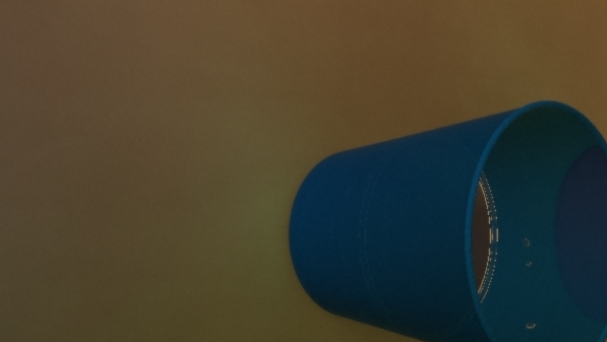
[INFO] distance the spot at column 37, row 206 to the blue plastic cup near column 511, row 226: 15.4 centimeters
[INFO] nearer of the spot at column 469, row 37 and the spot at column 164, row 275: the spot at column 164, row 275
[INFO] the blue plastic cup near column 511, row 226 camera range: 34.1 centimeters
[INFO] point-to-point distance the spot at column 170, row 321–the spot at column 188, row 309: 0.7 centimeters
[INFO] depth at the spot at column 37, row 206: 27.5 centimeters
